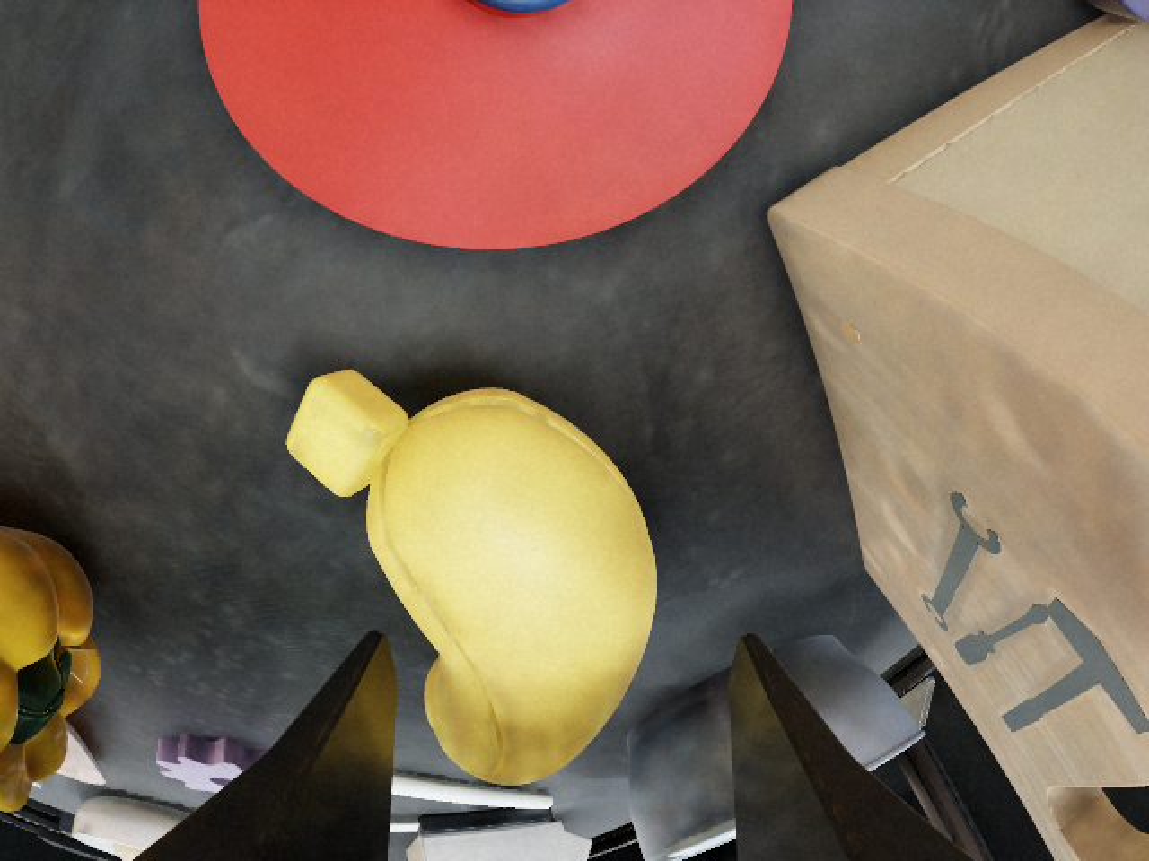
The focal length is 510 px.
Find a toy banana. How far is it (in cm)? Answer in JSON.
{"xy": [482, 467], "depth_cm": 4.6}
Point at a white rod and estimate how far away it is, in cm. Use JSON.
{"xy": [460, 790], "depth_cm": 16.6}
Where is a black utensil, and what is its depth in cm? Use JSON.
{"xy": [480, 818], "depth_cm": 20.7}
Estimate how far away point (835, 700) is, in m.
0.133
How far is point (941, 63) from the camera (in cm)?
5.1
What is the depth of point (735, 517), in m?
0.102
